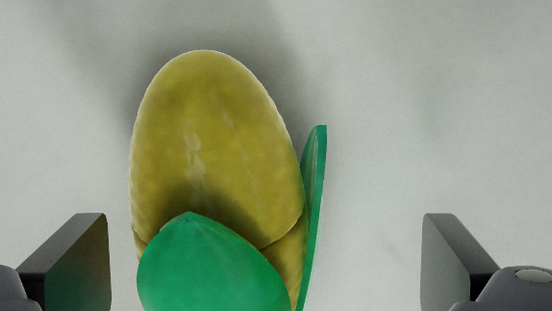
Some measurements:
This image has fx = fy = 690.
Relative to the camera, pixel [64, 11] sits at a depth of 151 millimeters.
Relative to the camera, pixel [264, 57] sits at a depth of 157 millimeters.
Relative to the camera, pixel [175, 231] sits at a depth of 127 millimeters.
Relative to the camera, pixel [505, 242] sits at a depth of 187 millimeters.
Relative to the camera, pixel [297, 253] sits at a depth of 148 millimeters.
